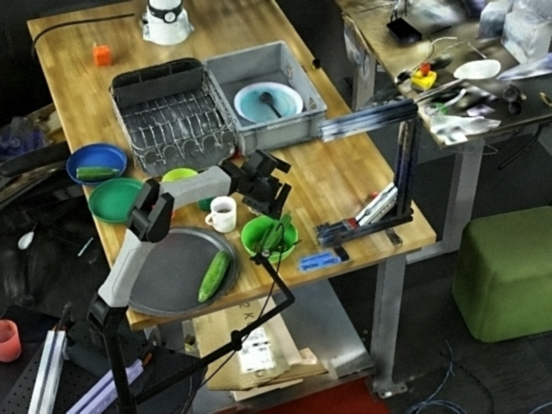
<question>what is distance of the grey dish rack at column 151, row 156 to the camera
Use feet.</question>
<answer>9.5</answer>
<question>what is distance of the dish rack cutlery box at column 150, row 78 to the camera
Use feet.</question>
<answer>10.4</answer>
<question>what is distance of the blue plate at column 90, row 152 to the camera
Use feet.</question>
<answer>10.1</answer>
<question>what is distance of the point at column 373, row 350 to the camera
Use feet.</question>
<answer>10.5</answer>
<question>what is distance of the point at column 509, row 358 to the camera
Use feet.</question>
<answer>11.3</answer>
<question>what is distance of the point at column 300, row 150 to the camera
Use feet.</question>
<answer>10.1</answer>
